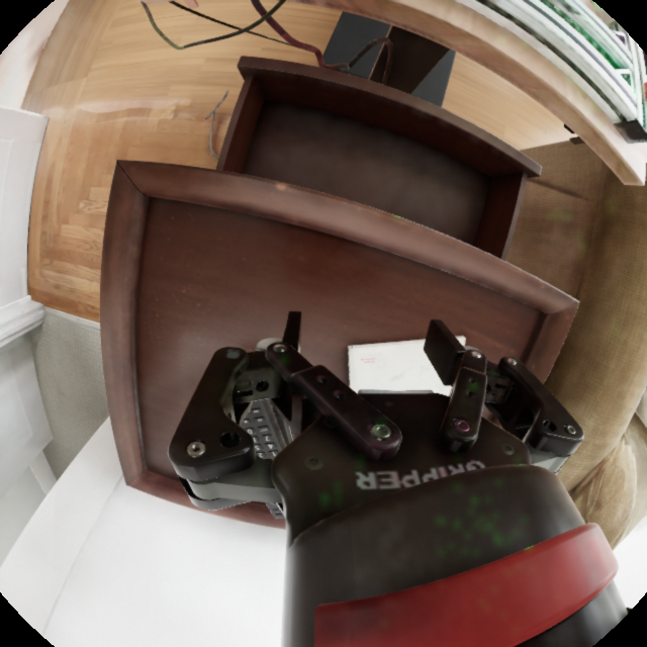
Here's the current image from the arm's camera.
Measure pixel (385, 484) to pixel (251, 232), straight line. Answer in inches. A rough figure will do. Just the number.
9

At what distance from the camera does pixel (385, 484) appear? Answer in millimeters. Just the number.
64

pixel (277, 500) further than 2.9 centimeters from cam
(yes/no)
yes

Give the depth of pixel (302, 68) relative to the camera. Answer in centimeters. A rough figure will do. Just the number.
21

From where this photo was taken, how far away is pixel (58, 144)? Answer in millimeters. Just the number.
664

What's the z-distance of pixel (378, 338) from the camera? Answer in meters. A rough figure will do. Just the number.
0.28

